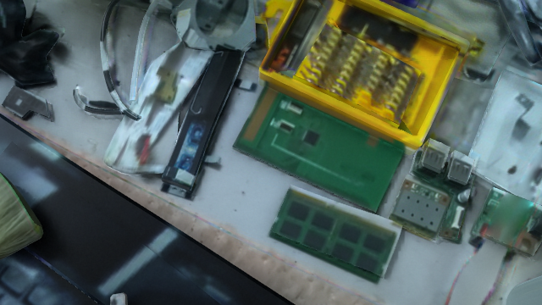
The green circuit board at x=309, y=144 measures 43 millimeters across.
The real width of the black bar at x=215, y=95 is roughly 19 millimeters.
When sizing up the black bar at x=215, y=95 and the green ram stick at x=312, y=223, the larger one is the black bar.
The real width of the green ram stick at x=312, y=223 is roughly 31 millimeters.
